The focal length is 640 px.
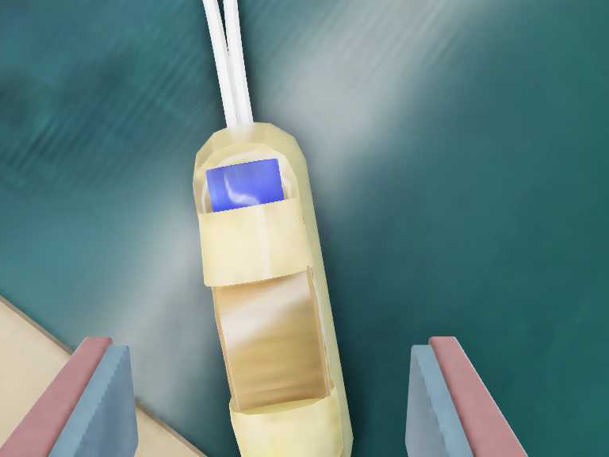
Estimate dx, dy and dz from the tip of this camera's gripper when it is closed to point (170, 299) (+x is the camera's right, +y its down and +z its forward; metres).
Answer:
(-0.030, -0.008, 0.061)

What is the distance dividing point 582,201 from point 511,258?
0.077 feet

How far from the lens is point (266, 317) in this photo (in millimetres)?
132

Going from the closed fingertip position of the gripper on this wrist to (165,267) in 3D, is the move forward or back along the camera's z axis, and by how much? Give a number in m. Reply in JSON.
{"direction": "forward", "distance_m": 0.061}

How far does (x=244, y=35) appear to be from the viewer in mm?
164

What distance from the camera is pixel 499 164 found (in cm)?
16.7

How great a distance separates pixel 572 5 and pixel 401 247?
0.248 ft

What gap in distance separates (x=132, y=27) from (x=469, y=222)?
0.10 metres

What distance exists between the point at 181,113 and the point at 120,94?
16mm

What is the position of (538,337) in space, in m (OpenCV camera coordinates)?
(0.062, 0.029, 0.171)

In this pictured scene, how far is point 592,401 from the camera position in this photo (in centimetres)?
17.2

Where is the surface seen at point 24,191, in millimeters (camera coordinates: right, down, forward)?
(-73, -10, 166)

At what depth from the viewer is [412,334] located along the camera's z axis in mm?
170

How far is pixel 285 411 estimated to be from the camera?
0.426 ft

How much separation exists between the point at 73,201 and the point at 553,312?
5.12 inches

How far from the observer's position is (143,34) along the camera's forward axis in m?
0.16

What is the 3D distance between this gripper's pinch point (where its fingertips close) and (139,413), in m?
0.07

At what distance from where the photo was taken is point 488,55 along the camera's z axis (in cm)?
16.5

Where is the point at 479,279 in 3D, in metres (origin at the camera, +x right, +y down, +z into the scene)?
(0.046, 0.014, 0.169)

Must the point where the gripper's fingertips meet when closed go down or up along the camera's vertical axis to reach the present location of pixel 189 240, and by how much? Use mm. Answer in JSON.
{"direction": "up", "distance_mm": 24}

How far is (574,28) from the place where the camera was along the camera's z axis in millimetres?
165

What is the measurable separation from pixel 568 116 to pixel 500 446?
0.11m
